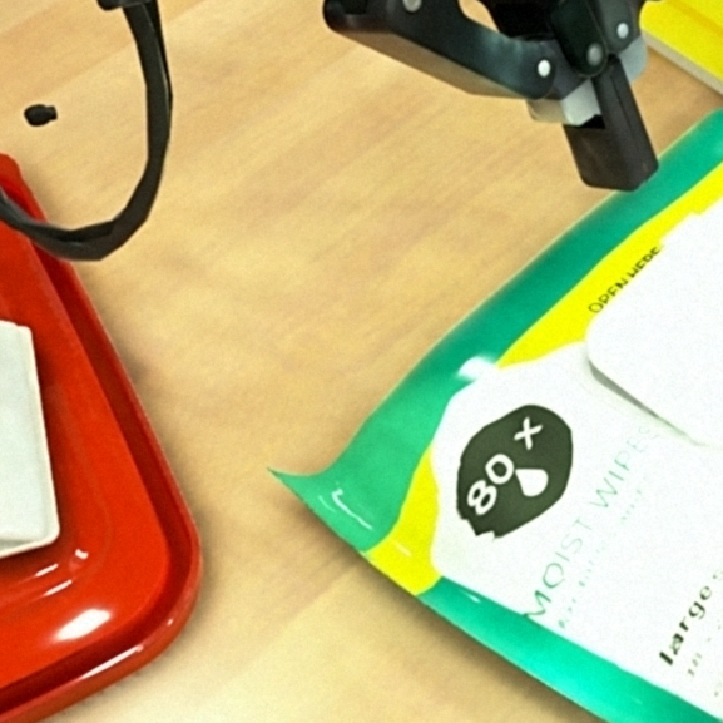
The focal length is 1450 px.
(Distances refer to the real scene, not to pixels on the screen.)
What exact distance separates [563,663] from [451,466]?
6.3 centimetres

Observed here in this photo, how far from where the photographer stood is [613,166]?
15.78 inches

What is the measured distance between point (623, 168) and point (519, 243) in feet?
0.359

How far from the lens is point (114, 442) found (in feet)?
1.482

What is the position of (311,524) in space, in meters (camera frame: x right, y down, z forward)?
(-0.015, 0.048, 0.437)

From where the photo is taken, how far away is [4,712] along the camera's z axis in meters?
0.406

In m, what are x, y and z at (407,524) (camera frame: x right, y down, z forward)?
(0.013, 0.046, 0.407)

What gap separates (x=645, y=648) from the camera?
359 mm

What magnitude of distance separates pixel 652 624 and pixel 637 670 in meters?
0.013

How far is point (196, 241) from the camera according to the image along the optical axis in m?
0.530

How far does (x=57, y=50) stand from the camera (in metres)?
0.623

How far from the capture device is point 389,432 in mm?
412

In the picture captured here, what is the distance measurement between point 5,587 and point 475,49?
0.658ft

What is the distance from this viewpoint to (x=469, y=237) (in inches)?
20.13
